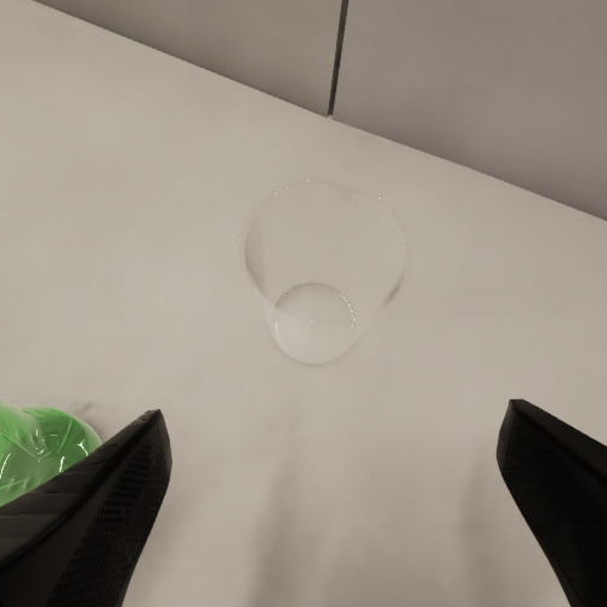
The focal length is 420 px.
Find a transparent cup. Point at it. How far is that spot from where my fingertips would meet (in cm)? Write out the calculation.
Where the fingertips would meet: pixel (335, 431), depth ≈ 12.6 cm
Transparent cup: pixel (316, 293), depth ≈ 27.3 cm
Ahead = object depth - fingertip depth = 27.3 - 12.6 = 14.7 cm
Right of the fingertips ≈ -0.7 cm
Down from the fingertips ≈ -5.0 cm
Straight-line distance = √(ahead² + right² + down²) = √(14.7² + (-0.7)² + (-5.0)²) = 15.5 cm
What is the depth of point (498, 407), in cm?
25.7
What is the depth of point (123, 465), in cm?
9.4
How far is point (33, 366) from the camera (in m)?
0.24
